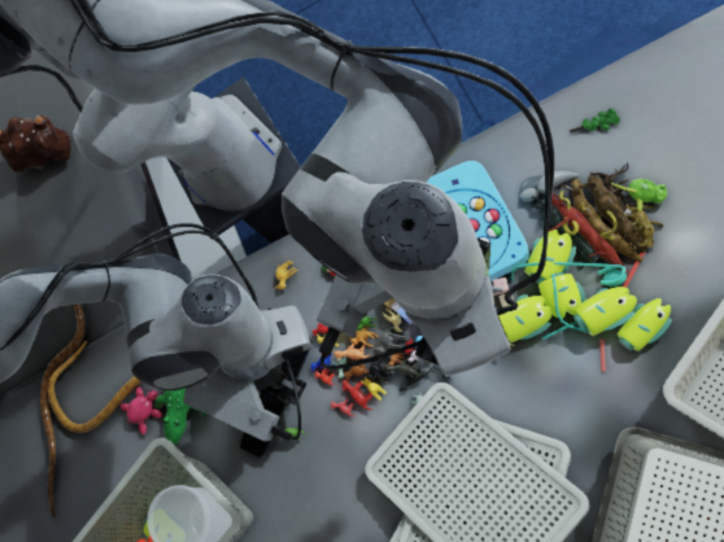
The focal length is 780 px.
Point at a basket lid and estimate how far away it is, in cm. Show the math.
Pixel: (570, 521)
Edges: (432, 540), (518, 439)
Apparent size = √((518 − 432)² + (540 − 439)²) = 133 px
Actual size ≈ 18.2 cm
Depth = focal length × actual size / apparent size = 780 × 18.2 / 133 = 106.7 cm
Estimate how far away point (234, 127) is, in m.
1.249
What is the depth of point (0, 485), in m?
1.396
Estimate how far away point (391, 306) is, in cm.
120.2
